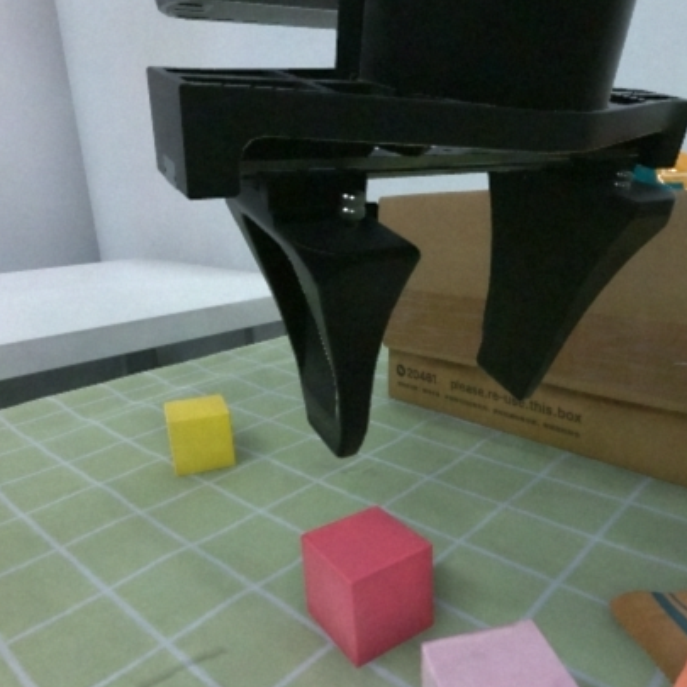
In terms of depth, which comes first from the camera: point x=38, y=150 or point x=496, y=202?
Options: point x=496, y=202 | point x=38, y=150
point x=496, y=202
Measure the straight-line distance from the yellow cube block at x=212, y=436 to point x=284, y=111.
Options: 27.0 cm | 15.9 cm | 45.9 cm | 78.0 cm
27.0 cm
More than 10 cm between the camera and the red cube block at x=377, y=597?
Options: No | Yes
Yes
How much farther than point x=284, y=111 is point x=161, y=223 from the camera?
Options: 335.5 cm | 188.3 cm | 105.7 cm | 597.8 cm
105.7 cm
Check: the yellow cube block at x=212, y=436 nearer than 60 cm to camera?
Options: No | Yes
Yes
